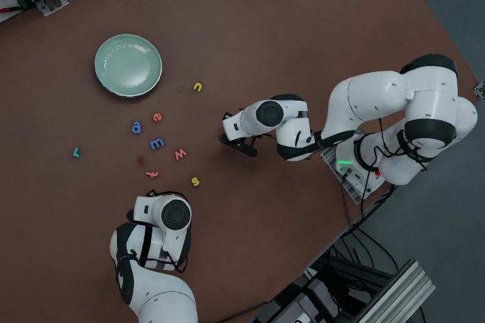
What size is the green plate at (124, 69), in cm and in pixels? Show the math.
Real size ~ 19.9 cm
Opposite edges: (94, 65), (161, 65)
Size in pixels = 161 - 94 = 67 px
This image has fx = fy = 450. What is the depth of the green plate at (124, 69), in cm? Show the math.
Depth = focal length * real size / size in pixels = 450 * 19.9 / 67 = 133.7 cm
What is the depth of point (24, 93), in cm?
131.6
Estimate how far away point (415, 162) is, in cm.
120.2
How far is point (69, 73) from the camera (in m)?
1.363
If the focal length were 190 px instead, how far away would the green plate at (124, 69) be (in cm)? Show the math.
Depth = focal length * real size / size in pixels = 190 * 19.9 / 67 = 56.4 cm
